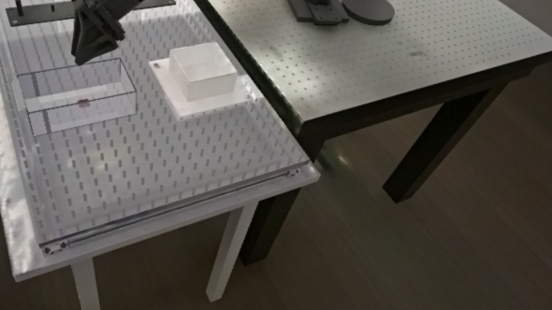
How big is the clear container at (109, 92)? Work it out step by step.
Physical size: about 21.0 cm
Edges: (17, 107), (132, 82)
Size in pixels = sqrt((132 - 17)^2 + (107 - 82)^2) = 118 px
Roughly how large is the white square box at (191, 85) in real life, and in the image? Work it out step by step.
Physical size: about 15.1 cm
Edges: (168, 98), (232, 64)
Size in pixels = sqrt((232 - 168)^2 + (98 - 64)^2) = 72 px
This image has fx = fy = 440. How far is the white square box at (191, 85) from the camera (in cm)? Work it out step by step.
Depth = focal length * physical size / size in pixels = 440 * 15.1 / 72 = 92.3 cm
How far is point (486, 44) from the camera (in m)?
1.18
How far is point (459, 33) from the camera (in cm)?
119.7
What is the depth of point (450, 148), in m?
1.56
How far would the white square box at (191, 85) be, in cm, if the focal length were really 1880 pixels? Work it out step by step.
Depth = focal length * physical size / size in pixels = 1880 * 15.1 / 72 = 394.3 cm
